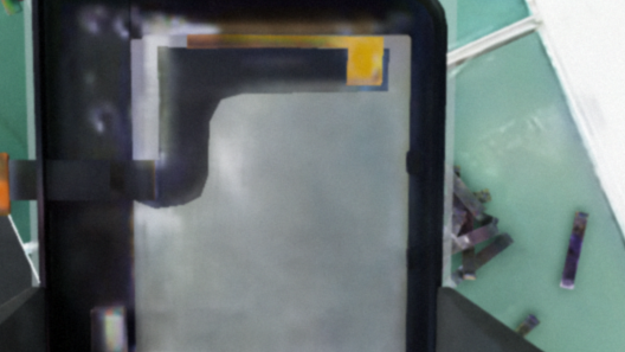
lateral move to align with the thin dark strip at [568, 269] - Right by 0.180 metres.
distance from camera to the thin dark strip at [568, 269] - 0.294 metres.
